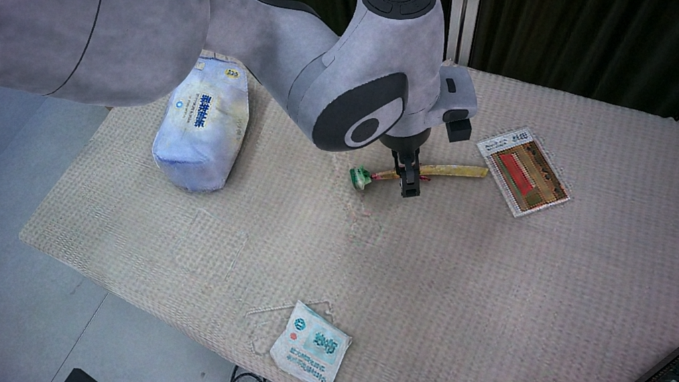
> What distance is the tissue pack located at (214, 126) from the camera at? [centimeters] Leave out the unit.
71.4
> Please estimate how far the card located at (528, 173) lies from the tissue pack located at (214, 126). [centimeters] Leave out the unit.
51.9
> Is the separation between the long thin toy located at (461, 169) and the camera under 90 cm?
yes
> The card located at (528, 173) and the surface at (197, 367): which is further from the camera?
surface at (197, 367)
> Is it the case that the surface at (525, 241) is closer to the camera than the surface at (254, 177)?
yes
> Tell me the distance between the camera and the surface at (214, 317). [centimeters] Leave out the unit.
65.0
